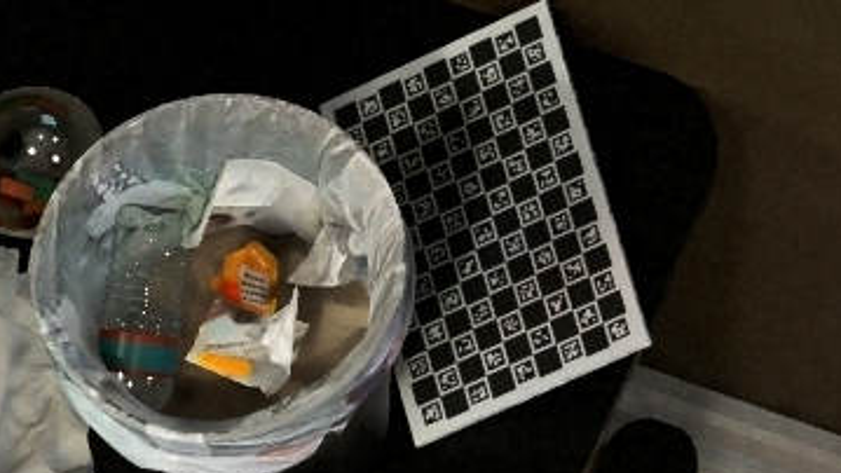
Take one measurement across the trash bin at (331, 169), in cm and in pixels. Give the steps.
True size ≈ 28.2 cm
Edge pixels: (30, 257), (404, 338)
Size in the image = √((404 - 30)² + (338 - 257)²) = 383 px
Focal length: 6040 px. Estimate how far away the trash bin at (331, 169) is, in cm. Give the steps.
Depth = focal length · true size / size in the image = 6040 · 28.2 / 383 = 444.7 cm
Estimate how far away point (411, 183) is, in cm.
462.1
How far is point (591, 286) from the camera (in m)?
4.527
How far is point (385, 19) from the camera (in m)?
4.704
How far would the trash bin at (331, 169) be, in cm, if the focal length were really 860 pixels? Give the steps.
Depth = focal length · true size / size in the image = 860 · 28.2 / 383 = 63.3 cm
